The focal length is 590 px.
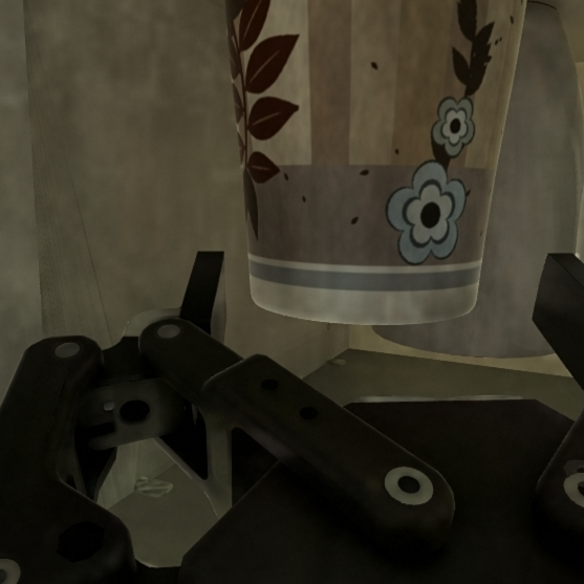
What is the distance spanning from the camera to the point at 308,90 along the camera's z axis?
0.142 meters

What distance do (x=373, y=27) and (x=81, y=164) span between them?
0.351 feet

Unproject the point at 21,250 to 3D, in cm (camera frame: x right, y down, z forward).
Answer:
(-7.1, -1.1, 15.5)

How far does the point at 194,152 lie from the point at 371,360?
21.8 centimetres

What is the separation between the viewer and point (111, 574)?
0.226 ft

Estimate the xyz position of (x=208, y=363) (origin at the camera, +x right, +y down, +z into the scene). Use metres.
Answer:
(-0.015, 0.013, 0.103)

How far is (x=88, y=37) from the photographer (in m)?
0.190

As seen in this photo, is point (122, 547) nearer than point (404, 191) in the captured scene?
Yes

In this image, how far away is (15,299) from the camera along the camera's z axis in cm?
15.4

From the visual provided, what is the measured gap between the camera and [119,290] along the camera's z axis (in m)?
0.213

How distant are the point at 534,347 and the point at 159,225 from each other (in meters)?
0.162

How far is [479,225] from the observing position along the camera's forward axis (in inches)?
6.33

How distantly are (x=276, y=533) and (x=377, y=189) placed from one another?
3.61 inches

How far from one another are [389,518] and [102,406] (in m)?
0.061

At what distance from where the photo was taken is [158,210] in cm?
23.0

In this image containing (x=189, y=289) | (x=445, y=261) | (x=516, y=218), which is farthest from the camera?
(x=516, y=218)

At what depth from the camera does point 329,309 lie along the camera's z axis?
0.504ft

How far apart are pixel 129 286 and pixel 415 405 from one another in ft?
0.480

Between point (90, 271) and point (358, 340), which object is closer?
point (90, 271)

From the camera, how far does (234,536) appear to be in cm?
7.5

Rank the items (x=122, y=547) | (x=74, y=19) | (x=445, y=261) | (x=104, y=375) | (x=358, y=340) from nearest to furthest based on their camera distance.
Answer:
(x=122, y=547)
(x=104, y=375)
(x=445, y=261)
(x=74, y=19)
(x=358, y=340)

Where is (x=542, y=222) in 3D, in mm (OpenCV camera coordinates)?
(101, -28, 238)

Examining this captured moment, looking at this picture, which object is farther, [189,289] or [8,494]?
[189,289]
